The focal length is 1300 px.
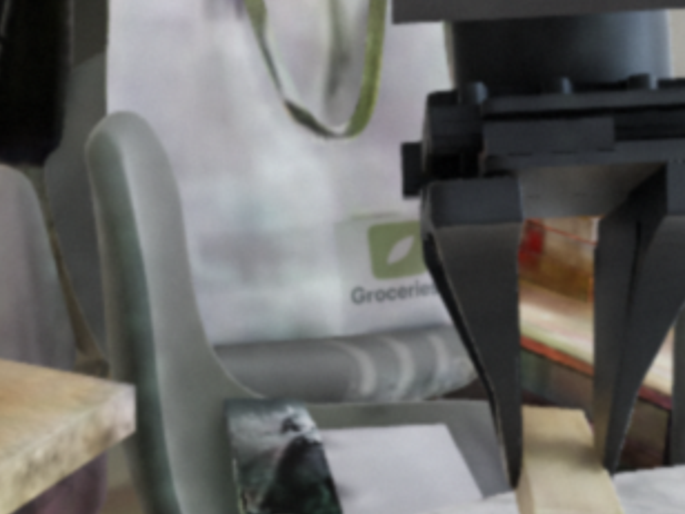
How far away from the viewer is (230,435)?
1.289 m

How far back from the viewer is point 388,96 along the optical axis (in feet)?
5.284

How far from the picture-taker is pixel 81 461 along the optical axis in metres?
0.718

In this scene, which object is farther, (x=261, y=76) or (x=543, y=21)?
(x=261, y=76)

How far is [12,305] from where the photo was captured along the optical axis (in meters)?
1.537

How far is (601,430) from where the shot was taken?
1.219 feet

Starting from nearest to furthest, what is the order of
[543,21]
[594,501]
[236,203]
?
[543,21] → [594,501] → [236,203]

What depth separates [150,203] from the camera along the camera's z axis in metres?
1.217

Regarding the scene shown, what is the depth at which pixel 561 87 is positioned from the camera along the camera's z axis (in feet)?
1.000

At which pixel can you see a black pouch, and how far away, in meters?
(283, 468), 1.214 meters

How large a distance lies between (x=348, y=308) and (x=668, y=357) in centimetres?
42.7

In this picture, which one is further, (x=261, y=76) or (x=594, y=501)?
(x=261, y=76)

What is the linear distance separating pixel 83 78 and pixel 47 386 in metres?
1.026

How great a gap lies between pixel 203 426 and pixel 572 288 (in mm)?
820

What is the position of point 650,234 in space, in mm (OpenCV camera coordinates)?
(73, -5, 311)

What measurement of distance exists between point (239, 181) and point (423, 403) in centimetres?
34.6

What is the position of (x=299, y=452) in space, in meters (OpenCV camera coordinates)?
(-0.042, 0.188, 1.244)

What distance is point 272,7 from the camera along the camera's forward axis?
1507 millimetres
